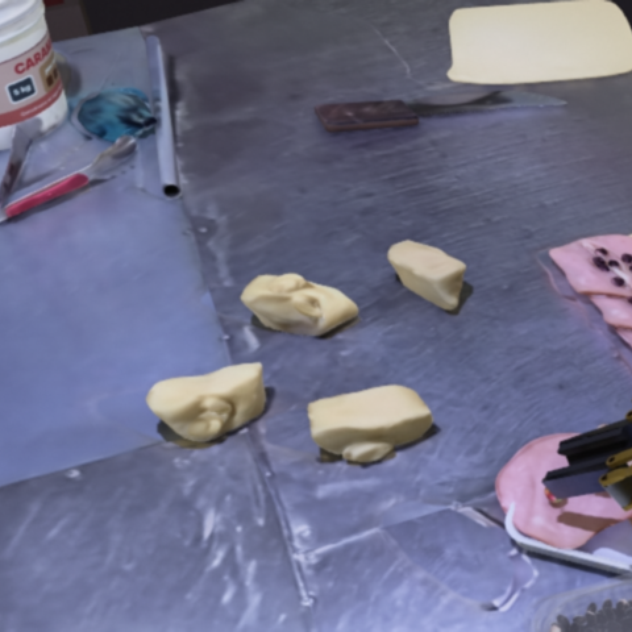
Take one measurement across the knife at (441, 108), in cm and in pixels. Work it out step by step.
Physical size ≈ 33.8 cm
Endpoints: (318, 119), (559, 99)
Size in pixels = sqrt((559 - 318)^2 + (119 - 99)^2) = 242 px
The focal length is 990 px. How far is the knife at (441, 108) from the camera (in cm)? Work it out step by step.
Depth = focal length * physical size / size in pixels = 990 * 33.8 / 242 = 138.3 cm
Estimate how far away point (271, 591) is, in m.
0.82
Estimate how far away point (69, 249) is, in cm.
121.6
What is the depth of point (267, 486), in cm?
90.5
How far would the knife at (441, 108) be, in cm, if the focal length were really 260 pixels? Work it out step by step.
Depth = focal length * physical size / size in pixels = 260 * 33.8 / 242 = 36.3 cm
